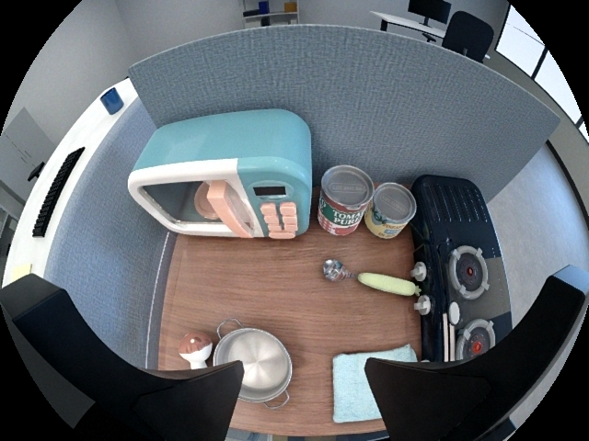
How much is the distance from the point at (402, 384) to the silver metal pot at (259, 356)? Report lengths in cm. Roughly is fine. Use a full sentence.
The vector from the point at (402, 384) to the silver metal pot at (259, 356) has a length of 23 cm.
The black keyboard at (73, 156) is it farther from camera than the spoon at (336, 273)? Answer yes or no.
yes
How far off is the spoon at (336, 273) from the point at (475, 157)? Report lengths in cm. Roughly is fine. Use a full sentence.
A straight line from the point at (475, 157) to the spoon at (336, 273) would be 32 cm long.
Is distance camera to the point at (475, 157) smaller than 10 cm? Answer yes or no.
no
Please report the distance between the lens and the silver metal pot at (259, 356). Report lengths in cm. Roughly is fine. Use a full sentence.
The distance between the camera and the silver metal pot at (259, 356) comes out to 23 cm.
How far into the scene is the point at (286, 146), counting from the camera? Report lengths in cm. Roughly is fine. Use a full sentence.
The distance from the camera to the point at (286, 146) is 19 cm.
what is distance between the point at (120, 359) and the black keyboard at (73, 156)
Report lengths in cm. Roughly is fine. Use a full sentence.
Measured point to point, the point at (120, 359) and the black keyboard at (73, 156) are 91 cm apart.
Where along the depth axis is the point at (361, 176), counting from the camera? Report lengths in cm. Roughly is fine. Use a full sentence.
The point at (361, 176) is at a depth of 26 cm.
